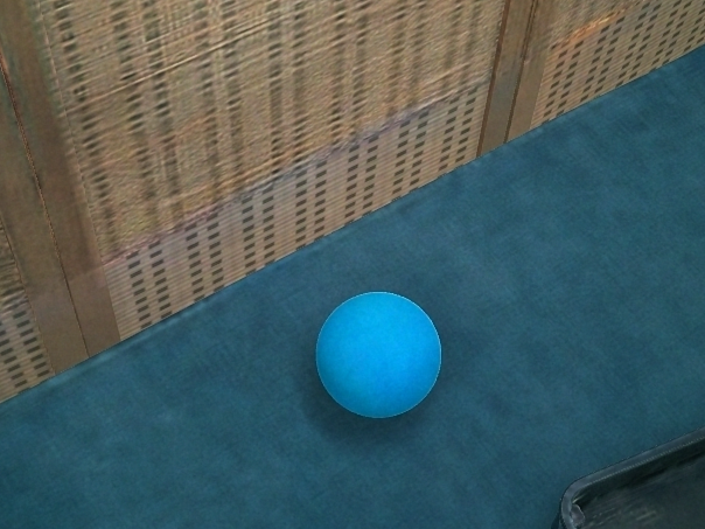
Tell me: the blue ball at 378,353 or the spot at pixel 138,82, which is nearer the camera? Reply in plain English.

Comparing the blue ball at 378,353 with the spot at pixel 138,82, the nearer to the camera is the blue ball at 378,353.

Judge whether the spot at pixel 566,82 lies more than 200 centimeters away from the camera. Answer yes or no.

no

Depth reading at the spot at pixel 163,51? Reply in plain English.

The spot at pixel 163,51 sits 92 centimeters from the camera.

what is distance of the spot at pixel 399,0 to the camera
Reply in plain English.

The estimated depth of the spot at pixel 399,0 from the camera is 103 centimeters.

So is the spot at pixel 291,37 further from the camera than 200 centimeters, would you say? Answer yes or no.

no

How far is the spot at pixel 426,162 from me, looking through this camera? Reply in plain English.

Looking through the camera, the spot at pixel 426,162 is about 128 centimeters away.

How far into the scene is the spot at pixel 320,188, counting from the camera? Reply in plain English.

Relative to the camera, the spot at pixel 320,188 sits at a depth of 119 centimeters.

